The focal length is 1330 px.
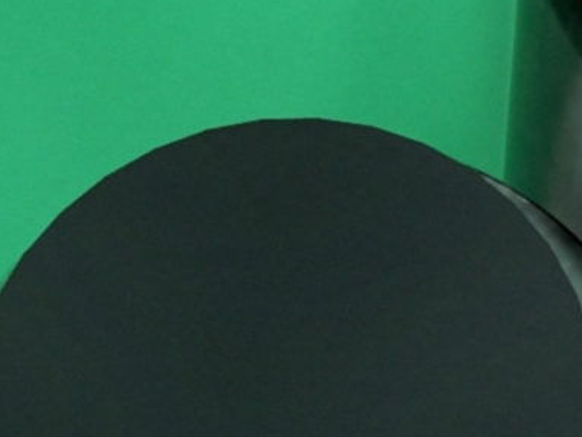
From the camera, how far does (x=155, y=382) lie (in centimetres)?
12.9

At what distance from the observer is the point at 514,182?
0.611ft

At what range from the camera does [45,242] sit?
137 millimetres

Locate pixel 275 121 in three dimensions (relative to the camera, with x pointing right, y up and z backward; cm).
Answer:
(-0.2, 1.0, -14.2)

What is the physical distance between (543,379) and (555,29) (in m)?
0.05

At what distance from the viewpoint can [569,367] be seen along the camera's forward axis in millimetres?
126

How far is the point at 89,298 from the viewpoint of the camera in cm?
13.4

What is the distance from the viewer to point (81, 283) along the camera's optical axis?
13.5 cm

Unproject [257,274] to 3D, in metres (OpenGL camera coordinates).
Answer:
(-0.003, -0.006, -0.133)

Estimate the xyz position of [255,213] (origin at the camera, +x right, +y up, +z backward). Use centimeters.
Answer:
(-0.4, 0.1, -13.7)

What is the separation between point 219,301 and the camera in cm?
13.2

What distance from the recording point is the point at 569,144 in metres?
0.16

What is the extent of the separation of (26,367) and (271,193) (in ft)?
0.10

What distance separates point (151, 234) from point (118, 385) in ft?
0.05

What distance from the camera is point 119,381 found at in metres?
0.13
